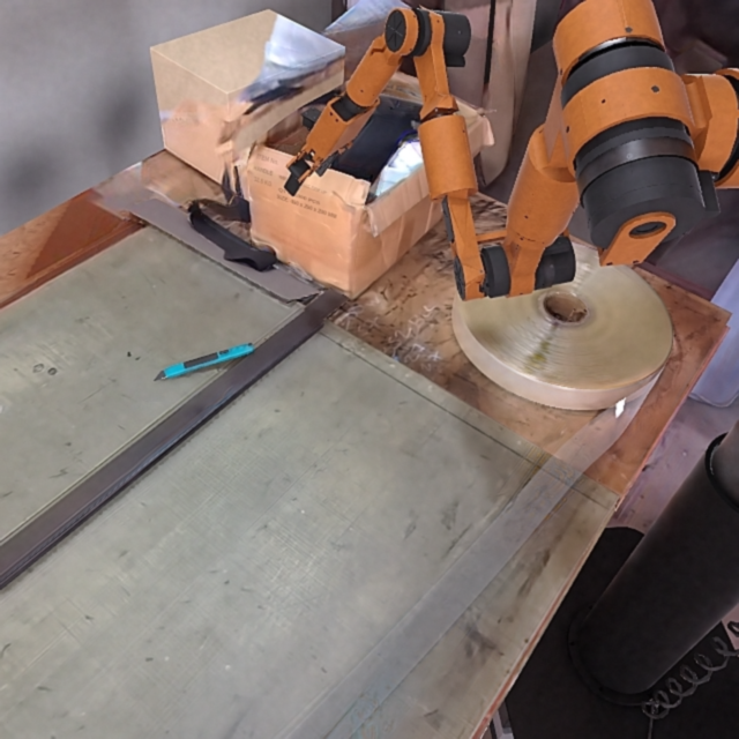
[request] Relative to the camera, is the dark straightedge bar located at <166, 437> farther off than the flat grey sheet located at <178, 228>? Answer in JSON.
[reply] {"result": false}
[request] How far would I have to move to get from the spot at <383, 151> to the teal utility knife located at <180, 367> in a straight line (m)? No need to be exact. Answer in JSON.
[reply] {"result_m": 0.5}
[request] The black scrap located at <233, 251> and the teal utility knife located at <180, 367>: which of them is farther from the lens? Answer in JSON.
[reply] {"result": "black scrap"}
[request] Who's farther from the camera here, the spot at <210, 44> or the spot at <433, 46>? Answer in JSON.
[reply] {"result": "spot at <210, 44>"}
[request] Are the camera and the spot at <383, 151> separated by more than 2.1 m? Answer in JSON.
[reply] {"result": false}
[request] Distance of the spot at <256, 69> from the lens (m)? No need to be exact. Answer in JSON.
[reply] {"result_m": 1.4}
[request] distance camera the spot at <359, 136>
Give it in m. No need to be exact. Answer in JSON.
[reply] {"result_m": 1.3}
